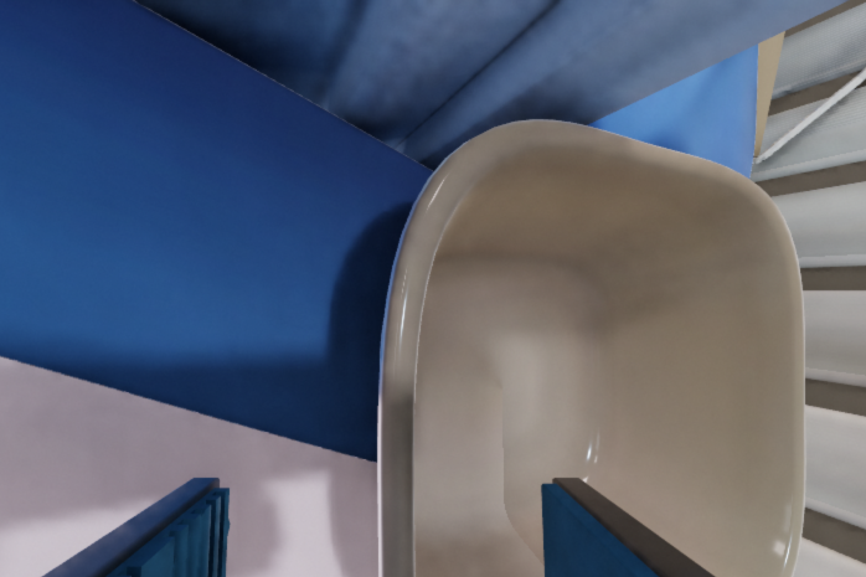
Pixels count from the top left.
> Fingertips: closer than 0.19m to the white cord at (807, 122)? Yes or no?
No.
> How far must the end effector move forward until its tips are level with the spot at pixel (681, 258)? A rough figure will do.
About 4in, forward only.
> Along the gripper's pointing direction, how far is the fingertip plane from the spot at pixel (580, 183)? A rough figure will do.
Something like 2in.
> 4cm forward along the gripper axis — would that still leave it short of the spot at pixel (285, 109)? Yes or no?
Yes.
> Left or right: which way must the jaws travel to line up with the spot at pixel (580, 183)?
It's right for the spot at pixel (580, 183).
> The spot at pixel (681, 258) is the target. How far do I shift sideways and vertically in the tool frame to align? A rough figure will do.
Shift 6in right and 3in up.
